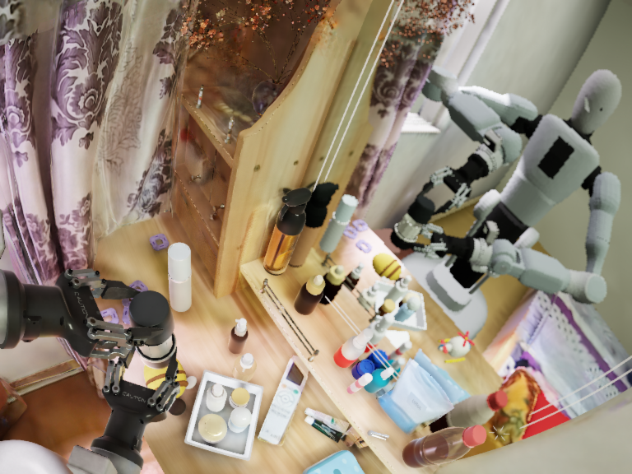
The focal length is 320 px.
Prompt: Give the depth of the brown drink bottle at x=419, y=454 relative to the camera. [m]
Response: ~0.41 m

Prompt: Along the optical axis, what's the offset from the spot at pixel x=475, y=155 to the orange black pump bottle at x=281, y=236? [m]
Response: ~0.25 m

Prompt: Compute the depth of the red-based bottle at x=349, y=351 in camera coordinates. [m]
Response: ~0.51 m

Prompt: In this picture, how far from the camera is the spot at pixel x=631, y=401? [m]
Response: ~0.22 m

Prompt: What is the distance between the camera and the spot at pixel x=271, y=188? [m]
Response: ~0.53 m

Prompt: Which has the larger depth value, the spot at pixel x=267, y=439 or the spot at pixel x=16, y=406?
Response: the spot at pixel x=16, y=406

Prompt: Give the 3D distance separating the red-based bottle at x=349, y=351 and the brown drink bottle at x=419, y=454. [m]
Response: ~0.22 m

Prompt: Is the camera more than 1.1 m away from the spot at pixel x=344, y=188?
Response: no

